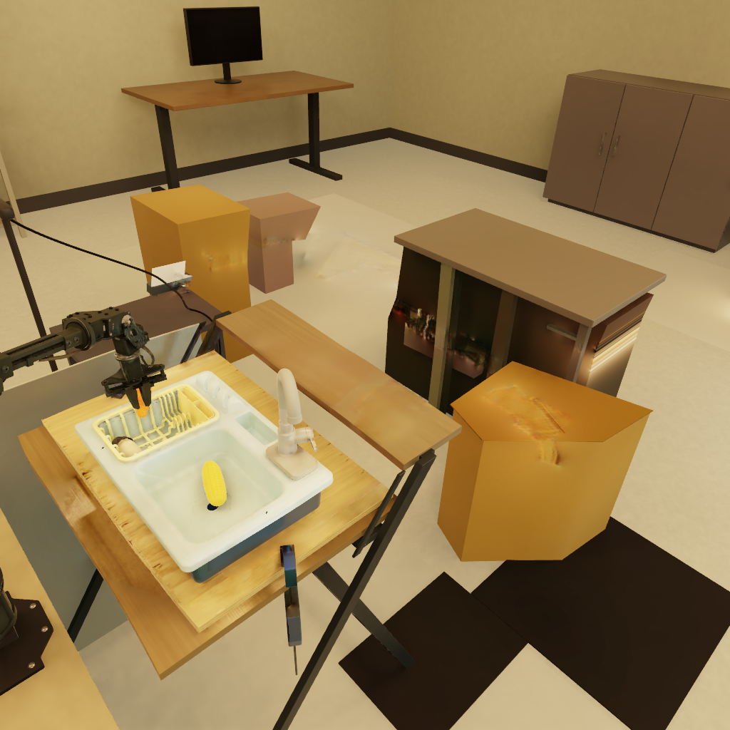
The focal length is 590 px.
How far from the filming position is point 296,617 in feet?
2.88

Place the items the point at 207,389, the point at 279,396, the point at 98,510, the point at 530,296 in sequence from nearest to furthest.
1. the point at 279,396
2. the point at 98,510
3. the point at 207,389
4. the point at 530,296

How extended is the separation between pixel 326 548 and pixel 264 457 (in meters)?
0.18

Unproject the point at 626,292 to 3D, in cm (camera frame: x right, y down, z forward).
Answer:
(78.7, -21.7, 177.1)

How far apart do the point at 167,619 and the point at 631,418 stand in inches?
50.55

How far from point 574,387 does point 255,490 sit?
1.09 meters

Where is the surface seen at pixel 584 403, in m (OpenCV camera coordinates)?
(0.616, 0.107, 1.652)

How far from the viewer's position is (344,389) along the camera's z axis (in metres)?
1.13

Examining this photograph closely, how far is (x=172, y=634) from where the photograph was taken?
80.8 cm

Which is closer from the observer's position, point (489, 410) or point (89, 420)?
point (89, 420)

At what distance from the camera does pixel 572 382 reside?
1733 millimetres

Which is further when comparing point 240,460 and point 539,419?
point 539,419

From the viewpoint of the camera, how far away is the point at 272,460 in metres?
0.95

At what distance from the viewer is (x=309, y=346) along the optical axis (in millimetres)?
1249

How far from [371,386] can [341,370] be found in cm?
7.8

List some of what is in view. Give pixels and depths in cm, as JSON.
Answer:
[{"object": "yellow corn", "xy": [212, 484], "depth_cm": 94.5}, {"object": "yellow dish rack", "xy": [197, 416], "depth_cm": 105.7}]

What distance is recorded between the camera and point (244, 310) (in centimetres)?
136.6

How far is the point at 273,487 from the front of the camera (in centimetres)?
95.0
